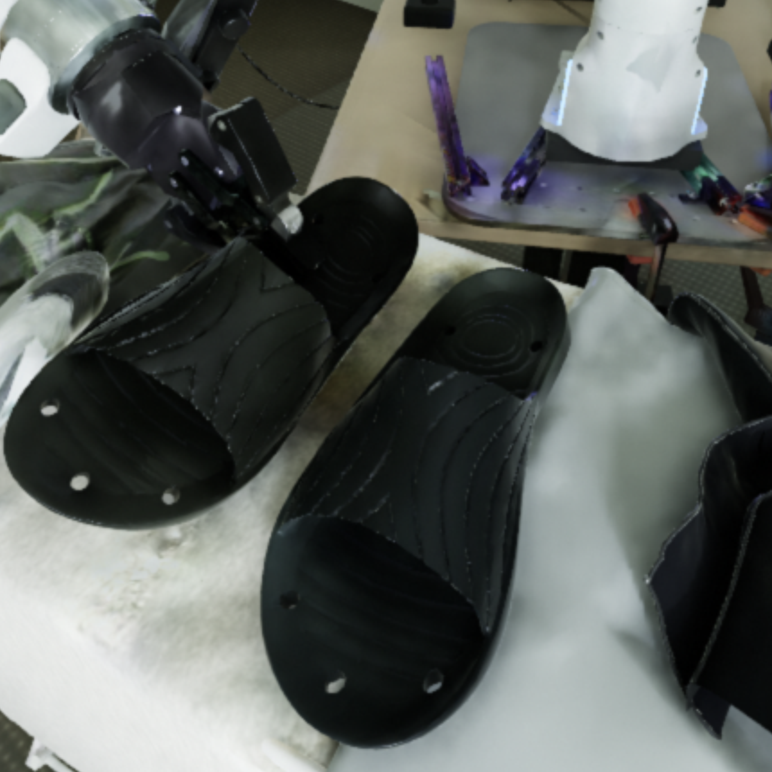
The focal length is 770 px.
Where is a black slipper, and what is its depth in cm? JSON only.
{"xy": [126, 408], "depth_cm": 39.6}
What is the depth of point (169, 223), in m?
0.522
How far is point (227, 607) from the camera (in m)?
0.366
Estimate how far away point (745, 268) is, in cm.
86.1
